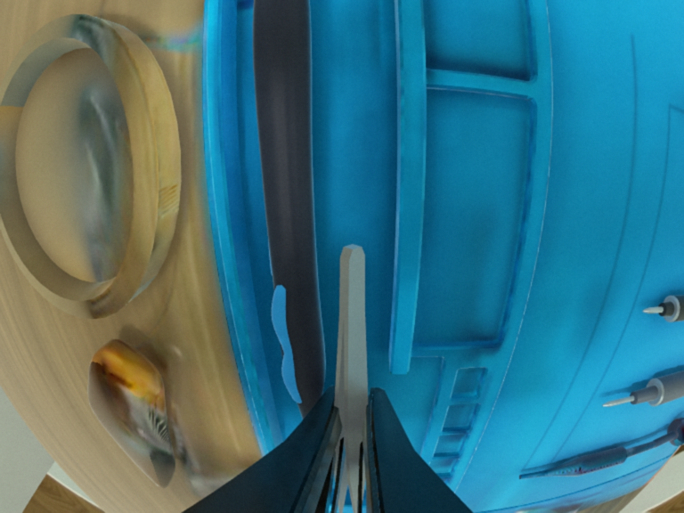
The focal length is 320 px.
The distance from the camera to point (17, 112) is 3 in.
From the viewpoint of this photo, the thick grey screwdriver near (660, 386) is 3 in away.
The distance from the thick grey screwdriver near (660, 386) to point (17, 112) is 12 in.
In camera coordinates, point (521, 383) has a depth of 4 in.
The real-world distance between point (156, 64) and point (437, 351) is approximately 5 in.
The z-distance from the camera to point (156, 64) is 3 in.
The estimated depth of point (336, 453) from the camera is 3 in.
